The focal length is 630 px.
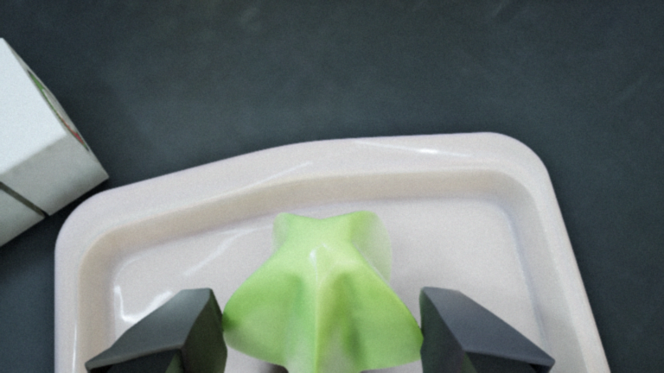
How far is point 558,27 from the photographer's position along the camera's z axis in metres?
0.224

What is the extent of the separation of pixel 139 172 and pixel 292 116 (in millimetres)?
53

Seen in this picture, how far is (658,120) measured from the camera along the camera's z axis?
0.697 ft

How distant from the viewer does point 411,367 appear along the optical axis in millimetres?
184

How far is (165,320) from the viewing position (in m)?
0.129

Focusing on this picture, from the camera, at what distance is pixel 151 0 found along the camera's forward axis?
0.227m

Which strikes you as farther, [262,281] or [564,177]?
[564,177]

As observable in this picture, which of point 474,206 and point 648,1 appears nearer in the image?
point 474,206

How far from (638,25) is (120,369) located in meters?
0.204

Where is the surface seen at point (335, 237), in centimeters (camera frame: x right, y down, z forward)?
(0.1, 1.0, 12.4)

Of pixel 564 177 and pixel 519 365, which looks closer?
pixel 519 365

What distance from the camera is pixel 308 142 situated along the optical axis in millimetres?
196

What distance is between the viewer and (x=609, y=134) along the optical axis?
0.211 metres

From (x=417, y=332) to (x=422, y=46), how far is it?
0.116 m

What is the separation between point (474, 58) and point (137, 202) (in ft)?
0.400

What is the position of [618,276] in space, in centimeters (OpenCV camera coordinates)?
(8.8, 2.8, 19.5)

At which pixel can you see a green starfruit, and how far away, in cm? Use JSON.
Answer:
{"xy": [321, 270], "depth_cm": 12.1}

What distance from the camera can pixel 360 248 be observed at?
0.433 feet
